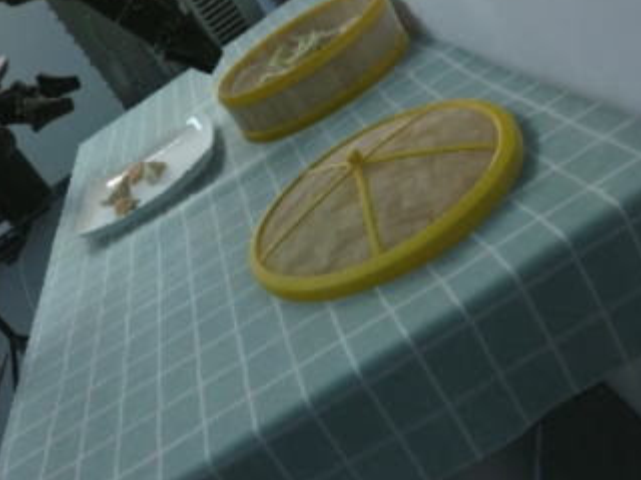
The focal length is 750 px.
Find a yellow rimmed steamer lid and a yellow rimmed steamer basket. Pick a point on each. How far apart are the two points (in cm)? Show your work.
Yellow rimmed steamer lid: pixel (405, 165), depth ≈ 61.5 cm
Yellow rimmed steamer basket: pixel (261, 105), depth ≈ 92.5 cm
Offset across the image ≈ 14.2 cm
Depth offset = 92.5 - 61.5 = 31.0 cm
Distance = sqrt(offset across the image^2 + depth offset^2) = sqrt(14.2^2 + 31.0^2) = 34.1 cm
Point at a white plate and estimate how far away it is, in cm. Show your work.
Position in the image: (191, 157)
Edge pixels: (76, 225), (214, 136)
Apparent span = sqrt((214 - 76)^2 + (225 - 136)^2) = 164 px
Physical span ≈ 23.9 cm
Depth = focal length * physical span / apparent span = 750 * 23.9 / 164 = 109.3 cm
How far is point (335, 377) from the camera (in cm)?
49.9
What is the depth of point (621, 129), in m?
0.539
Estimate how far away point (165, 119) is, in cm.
139.4
